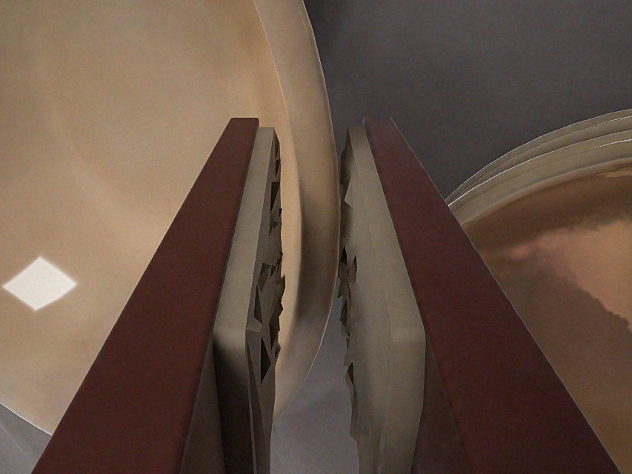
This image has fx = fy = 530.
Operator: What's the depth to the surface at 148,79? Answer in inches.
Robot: About 4.3 in.
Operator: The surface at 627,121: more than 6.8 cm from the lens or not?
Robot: yes
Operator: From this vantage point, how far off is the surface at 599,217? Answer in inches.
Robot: The depth is 5.3 in.
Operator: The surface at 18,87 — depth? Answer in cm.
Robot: Close to 12.6 cm.
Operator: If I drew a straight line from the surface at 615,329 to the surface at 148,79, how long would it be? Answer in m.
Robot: About 0.138 m, straight-line.
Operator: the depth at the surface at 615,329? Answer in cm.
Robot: It's about 15.1 cm away.
